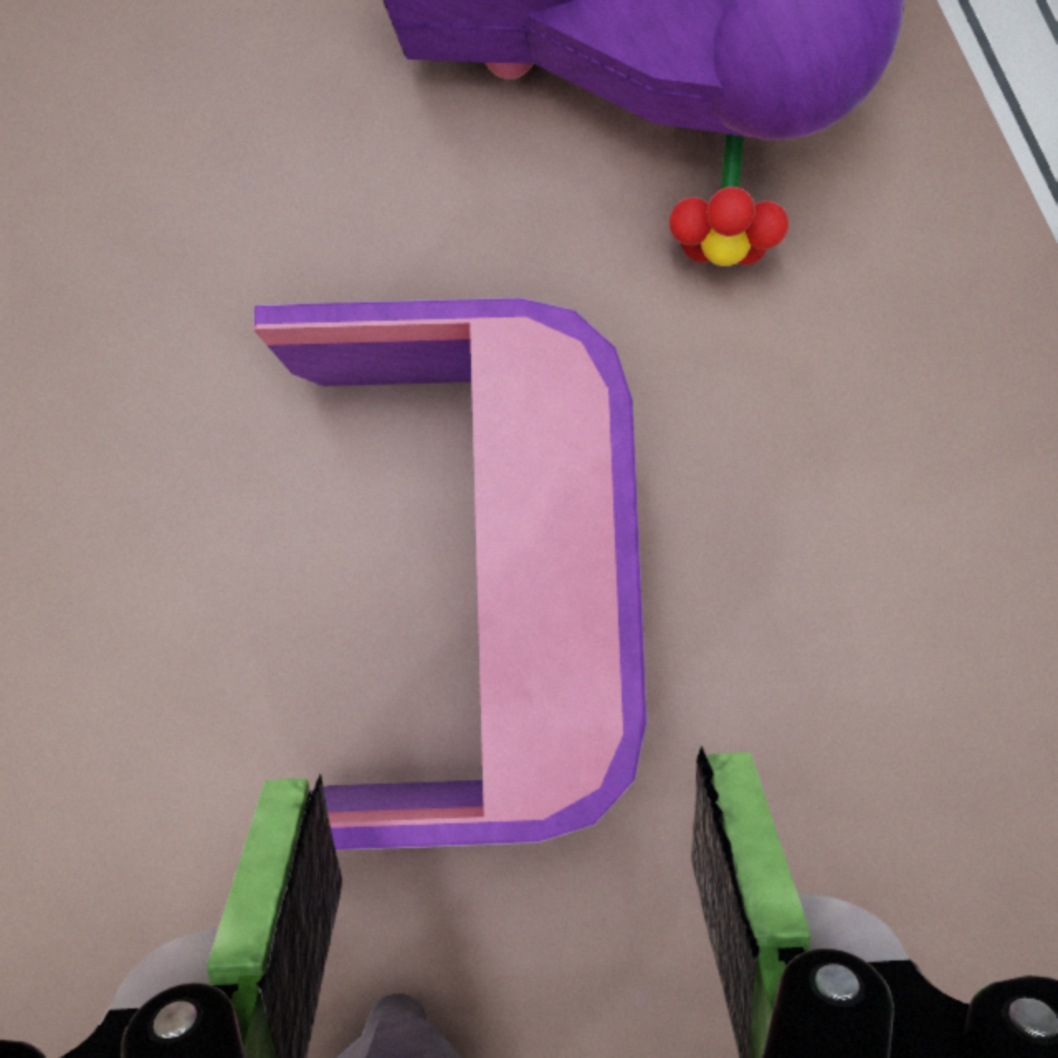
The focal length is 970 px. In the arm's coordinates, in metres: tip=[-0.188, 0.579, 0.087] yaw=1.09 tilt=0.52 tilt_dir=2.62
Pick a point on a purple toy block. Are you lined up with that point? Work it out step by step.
Purple toy block: at (577, 435)
Spot straight below the gripper: (513, 775)
Error right in the image ≈ 0.017 m
Error up in the image ≈ 0.065 m
Image right, in the arm's axes = (cos(yaw), sin(yaw)) = (cos(1.09), sin(1.09)) = (0.462, 0.887)
Image up, in the arm's axes = (-sin(yaw), cos(yaw)) = (-0.887, 0.462)
Move = error right × image right + error up × image up = 0.017 × (0.462, 0.887) + 0.065 × (-0.887, 0.462) = (-0.050, 0.045) m
Target = tip + move = (-0.188, 0.579) + (-0.050, 0.045) = (-0.238, 0.624) m
Distance to move = √((-0.050)² + 0.045²) = 0.067 m
Lined up (within 0.02 m)? 0.067 ≥ 0.02, so no
